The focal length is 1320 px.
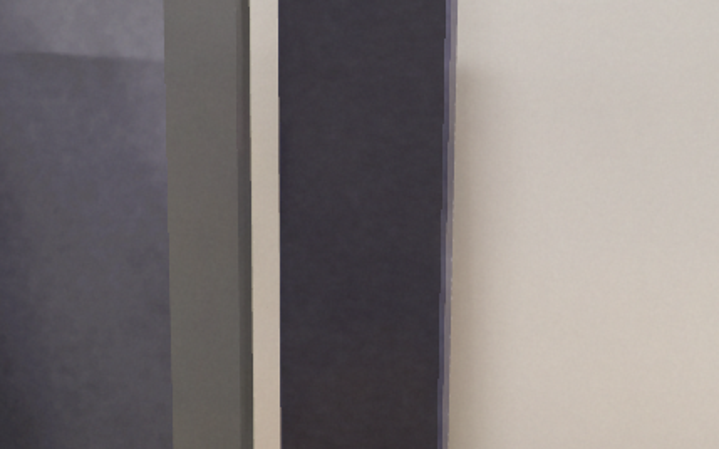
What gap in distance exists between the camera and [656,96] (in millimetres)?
236

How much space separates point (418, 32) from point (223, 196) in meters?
0.07

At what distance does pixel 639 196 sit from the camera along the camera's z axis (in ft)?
0.79

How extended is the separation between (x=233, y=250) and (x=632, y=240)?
8.1 cm

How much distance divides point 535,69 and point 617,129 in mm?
19

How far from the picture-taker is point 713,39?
0.758 feet

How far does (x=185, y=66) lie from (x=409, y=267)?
0.239ft

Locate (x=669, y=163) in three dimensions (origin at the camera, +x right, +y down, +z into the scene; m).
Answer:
(0.056, -0.011, 0.238)

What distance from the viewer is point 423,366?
224mm

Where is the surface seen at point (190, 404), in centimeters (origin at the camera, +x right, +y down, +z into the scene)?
(-3.6, 3.8, 28.1)

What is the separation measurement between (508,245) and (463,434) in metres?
0.04

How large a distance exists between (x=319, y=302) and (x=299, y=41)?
0.148ft

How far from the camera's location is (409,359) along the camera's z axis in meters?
0.23

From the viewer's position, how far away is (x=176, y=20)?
10.38 inches

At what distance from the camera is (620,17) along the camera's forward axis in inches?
9.28

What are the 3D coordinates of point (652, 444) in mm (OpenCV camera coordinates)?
(55, 42, 250)

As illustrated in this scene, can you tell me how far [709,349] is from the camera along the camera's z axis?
242 mm

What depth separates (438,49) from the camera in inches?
8.36

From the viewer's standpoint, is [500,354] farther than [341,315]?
Yes
